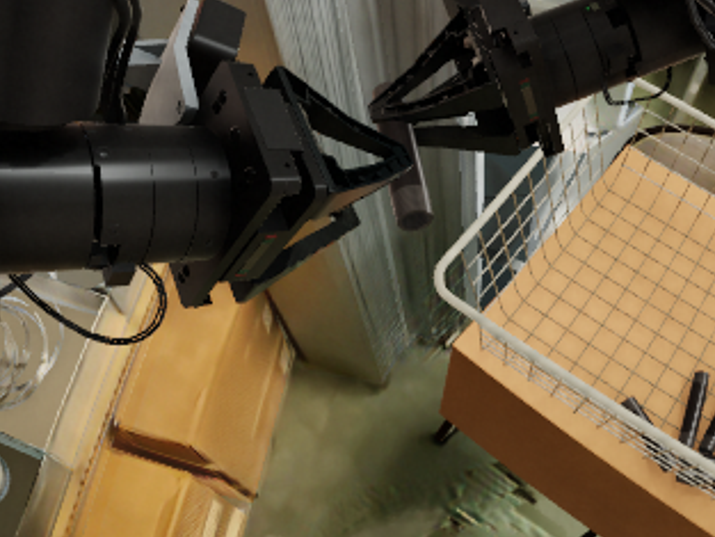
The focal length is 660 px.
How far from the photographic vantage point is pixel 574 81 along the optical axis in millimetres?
339

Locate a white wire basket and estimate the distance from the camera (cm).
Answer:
(558, 371), 58.9 cm

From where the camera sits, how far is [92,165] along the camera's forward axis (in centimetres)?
22.4

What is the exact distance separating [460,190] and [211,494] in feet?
2.248

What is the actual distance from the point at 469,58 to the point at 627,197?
593mm

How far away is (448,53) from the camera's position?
37.0 cm

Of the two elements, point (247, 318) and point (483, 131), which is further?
point (247, 318)

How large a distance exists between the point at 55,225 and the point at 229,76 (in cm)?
9.0

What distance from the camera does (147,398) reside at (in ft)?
3.356

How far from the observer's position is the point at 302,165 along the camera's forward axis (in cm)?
25.3

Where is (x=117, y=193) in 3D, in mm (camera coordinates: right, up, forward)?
(-86, 24, 226)

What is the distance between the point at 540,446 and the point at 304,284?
0.528m

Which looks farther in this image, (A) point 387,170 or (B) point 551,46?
(B) point 551,46

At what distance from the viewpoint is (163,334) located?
1079 mm

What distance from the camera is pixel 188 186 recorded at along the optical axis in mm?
244

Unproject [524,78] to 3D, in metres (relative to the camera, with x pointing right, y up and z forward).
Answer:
(0.087, 0.097, 0.325)

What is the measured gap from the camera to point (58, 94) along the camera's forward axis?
7.51 inches

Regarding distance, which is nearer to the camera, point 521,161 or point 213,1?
point 213,1
